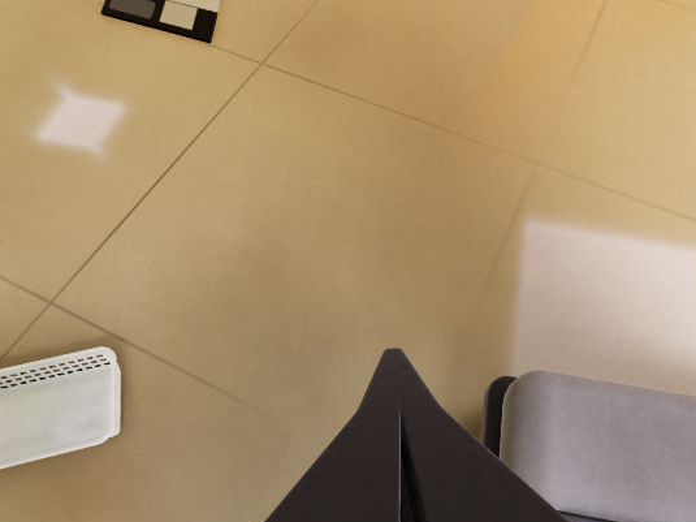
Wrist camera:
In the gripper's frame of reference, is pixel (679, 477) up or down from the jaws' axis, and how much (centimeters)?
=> 29.0 cm down
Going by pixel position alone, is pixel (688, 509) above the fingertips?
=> nope
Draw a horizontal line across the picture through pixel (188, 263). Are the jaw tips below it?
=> yep
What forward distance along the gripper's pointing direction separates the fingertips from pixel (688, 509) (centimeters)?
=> approximately 13.3 cm
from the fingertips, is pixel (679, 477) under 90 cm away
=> yep
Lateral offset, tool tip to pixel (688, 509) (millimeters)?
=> 271 mm right
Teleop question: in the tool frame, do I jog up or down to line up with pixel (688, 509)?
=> down
